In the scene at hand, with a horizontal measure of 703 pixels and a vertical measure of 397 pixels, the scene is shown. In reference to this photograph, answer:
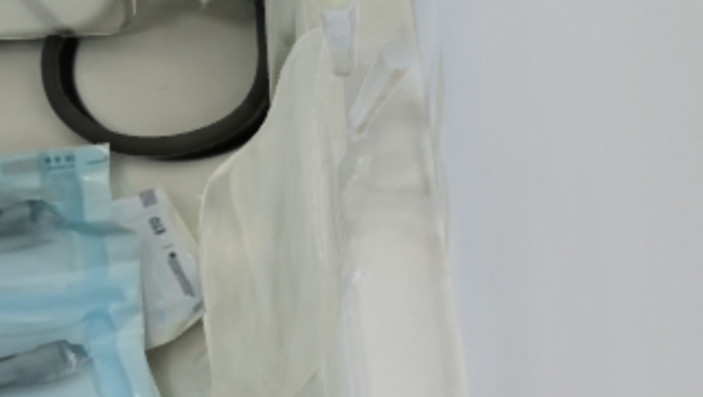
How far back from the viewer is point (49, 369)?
1.25m

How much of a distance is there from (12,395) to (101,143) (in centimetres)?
14.1

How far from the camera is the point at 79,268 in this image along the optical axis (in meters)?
1.29

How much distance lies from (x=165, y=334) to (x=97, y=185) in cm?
8.1

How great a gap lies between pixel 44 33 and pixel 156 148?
0.08 metres

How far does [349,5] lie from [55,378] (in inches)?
7.21

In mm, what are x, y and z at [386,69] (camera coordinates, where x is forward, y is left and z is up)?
(1155, -11, 41)

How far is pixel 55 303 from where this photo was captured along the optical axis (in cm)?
127.7

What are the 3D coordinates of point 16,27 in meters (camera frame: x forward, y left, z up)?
(1.385, 0.128, 0.065)

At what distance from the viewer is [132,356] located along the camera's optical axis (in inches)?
49.34

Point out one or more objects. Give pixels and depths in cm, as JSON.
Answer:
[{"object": "translucent bag", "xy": [246, 325], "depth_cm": 124.5}]

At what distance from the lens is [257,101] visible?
4.480 ft

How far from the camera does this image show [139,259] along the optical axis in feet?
4.23

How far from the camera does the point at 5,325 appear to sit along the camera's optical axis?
1.27 m

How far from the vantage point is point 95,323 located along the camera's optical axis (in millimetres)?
1269
